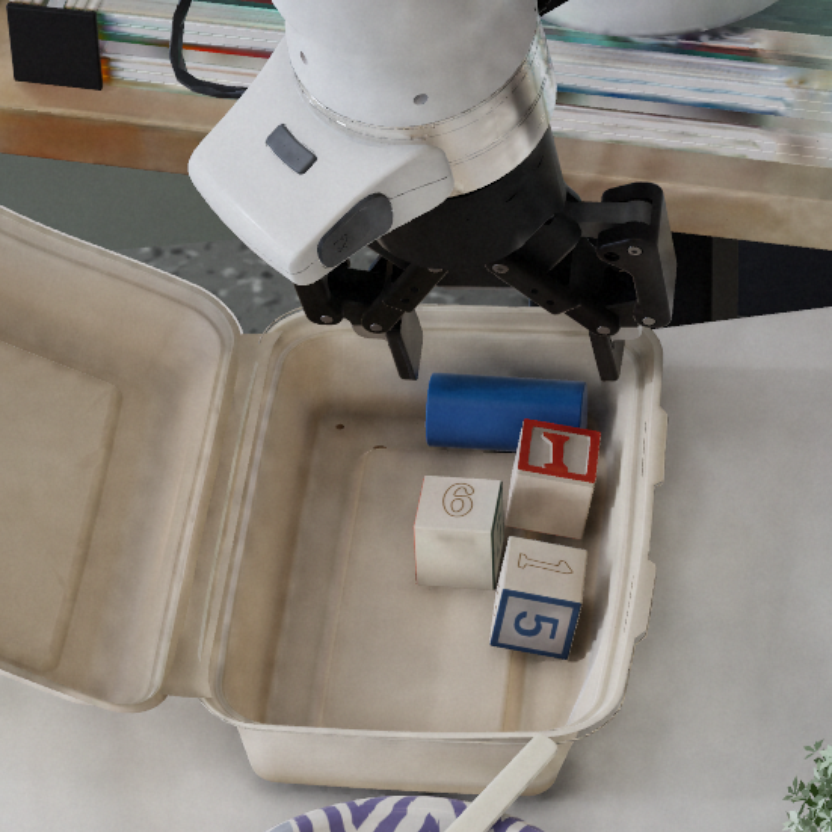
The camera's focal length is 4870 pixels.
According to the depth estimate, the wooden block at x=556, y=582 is 1.8 m from the camera.
